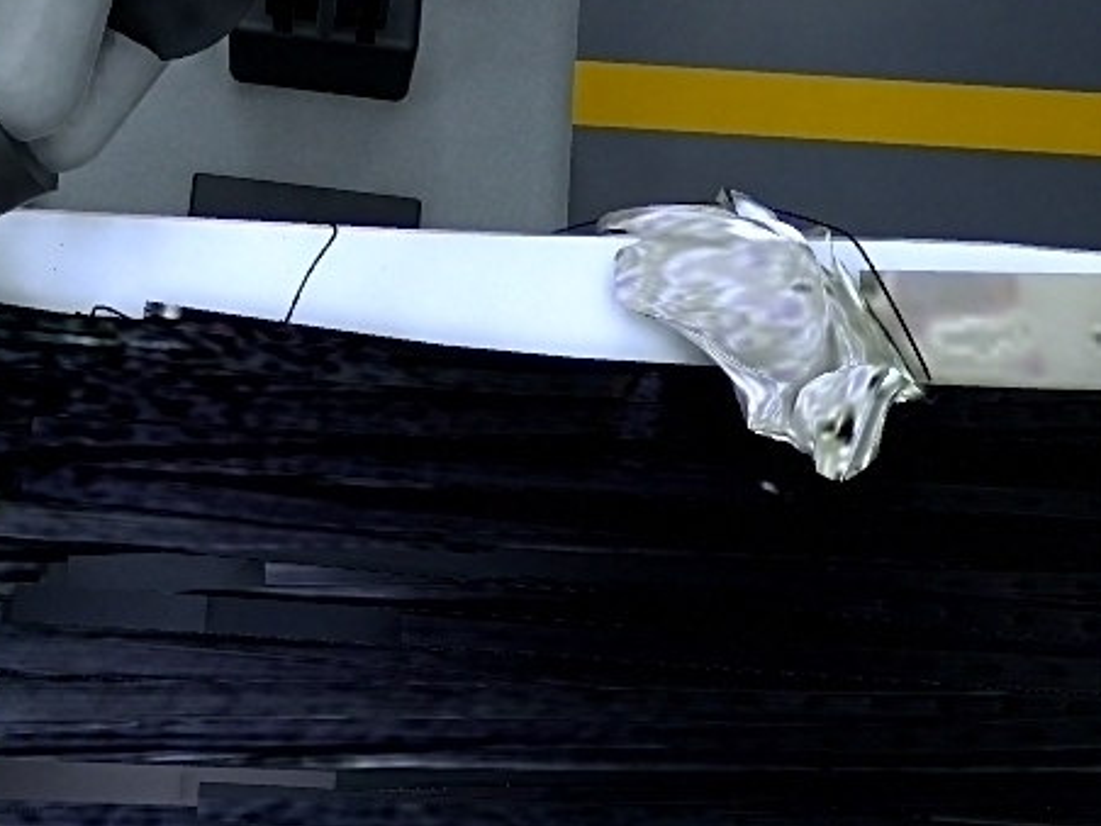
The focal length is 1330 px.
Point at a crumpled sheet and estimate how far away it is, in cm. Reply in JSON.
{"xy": [839, 395], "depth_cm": 48.1}
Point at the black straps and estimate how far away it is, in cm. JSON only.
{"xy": [895, 671], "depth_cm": 49.6}
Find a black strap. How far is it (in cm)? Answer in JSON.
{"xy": [71, 785], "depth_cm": 45.9}
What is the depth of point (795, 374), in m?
0.486
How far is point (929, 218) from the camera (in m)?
1.422
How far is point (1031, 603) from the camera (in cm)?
50.6
